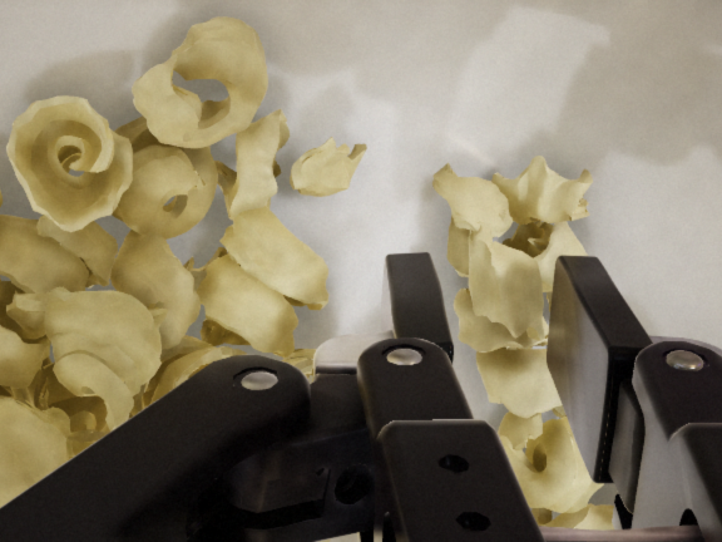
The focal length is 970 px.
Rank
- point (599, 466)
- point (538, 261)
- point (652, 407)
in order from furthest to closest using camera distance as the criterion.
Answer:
point (538, 261), point (599, 466), point (652, 407)

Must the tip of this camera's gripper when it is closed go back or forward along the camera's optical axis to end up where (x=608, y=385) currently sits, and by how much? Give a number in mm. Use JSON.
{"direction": "back", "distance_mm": 36}

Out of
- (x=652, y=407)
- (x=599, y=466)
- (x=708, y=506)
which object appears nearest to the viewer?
(x=708, y=506)

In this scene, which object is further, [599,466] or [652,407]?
[599,466]

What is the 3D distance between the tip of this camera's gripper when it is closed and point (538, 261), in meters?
0.017

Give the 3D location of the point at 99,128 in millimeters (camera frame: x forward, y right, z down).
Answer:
(154, -42, -23)

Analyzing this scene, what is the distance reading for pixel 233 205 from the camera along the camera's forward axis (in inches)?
6.70

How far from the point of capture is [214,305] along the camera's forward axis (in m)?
0.171

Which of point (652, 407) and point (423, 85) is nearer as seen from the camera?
point (652, 407)

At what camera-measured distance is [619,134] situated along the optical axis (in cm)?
17.5

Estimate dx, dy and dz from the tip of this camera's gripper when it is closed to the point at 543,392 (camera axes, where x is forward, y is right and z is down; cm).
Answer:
(1.5, 1.3, 1.7)

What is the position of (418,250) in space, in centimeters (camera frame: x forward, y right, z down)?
(19.3, 1.1, -0.4)

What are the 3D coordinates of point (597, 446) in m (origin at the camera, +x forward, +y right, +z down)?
(0.137, 0.033, 0.025)

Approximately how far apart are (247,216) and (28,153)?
3.8cm

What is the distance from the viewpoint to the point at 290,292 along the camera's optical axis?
171 mm

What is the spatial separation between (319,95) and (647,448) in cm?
9.5

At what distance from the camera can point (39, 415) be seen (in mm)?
153

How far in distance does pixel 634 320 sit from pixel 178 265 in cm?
7.8

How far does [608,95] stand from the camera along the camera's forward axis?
170mm

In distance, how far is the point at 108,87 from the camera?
0.168 m

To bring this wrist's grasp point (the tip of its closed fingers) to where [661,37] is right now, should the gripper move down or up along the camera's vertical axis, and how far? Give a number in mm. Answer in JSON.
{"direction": "up", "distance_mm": 44}

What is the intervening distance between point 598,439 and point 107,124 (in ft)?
0.294

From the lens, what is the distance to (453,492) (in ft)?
0.289

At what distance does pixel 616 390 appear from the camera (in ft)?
0.434

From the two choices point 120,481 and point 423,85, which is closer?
point 120,481

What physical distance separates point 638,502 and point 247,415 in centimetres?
5.0

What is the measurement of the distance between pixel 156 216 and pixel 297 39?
0.040 m
